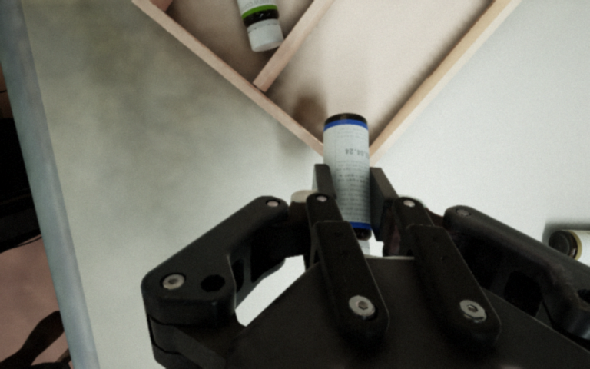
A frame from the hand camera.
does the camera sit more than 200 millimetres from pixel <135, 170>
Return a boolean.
true
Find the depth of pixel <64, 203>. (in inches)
10.0 inches
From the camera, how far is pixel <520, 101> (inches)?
9.1 inches
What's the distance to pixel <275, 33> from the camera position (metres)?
0.202 metres
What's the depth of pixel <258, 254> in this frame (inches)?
5.0 inches
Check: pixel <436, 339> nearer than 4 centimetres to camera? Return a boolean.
false
